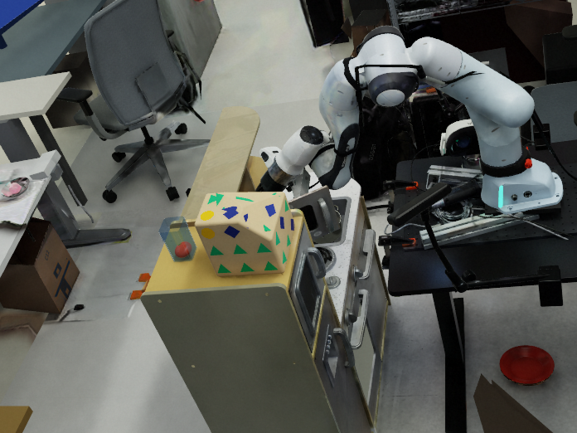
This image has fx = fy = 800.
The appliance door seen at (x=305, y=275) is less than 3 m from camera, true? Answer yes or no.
yes
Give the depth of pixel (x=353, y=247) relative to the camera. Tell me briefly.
2.67 m or so.
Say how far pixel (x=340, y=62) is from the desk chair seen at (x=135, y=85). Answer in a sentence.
I get 2.03 m.
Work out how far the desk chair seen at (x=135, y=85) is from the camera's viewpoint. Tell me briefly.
3.84 m.
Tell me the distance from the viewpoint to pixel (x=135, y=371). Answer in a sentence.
I'd say 3.26 m.
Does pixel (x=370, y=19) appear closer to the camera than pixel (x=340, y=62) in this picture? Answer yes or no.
no
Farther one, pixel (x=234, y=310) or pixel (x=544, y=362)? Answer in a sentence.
Pixel (x=544, y=362) lies farther out.
